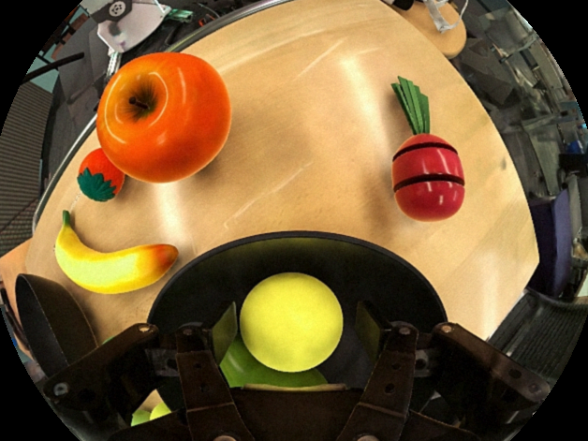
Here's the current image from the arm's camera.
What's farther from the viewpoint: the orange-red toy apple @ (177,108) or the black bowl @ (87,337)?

The black bowl is the farther one.

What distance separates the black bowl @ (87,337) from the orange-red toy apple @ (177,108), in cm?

24.7 cm

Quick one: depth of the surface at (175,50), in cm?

The surface at (175,50) sits about 17.4 cm away.

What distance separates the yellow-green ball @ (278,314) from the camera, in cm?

The yellow-green ball @ (278,314) sits about 8.8 cm away.

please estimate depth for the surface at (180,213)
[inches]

Roughly 5.7 in.

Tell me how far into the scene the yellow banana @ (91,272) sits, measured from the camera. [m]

It's about 0.108 m away.

